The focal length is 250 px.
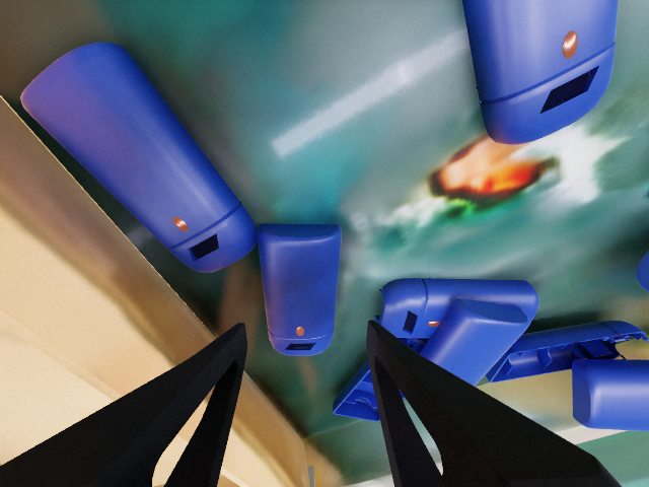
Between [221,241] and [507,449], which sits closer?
[507,449]

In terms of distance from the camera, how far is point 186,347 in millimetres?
132

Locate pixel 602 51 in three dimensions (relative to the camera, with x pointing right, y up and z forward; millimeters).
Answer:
(94, 65, 83)

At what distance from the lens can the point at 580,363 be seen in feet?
0.528

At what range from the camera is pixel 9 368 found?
167mm

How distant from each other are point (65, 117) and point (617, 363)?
308 mm

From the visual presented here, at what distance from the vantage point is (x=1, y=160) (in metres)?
0.083

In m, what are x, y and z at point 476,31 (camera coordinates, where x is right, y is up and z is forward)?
(0.053, 0.074, 0.087)

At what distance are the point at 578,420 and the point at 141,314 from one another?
26.9cm

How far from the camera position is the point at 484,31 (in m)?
0.085

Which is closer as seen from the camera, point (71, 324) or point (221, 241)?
point (71, 324)

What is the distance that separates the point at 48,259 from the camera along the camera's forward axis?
82 millimetres

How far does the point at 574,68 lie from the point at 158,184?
0.155m

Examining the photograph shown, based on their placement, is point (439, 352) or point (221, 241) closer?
point (221, 241)

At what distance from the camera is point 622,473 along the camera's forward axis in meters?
0.229

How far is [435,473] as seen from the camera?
77mm

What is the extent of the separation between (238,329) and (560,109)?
0.483ft
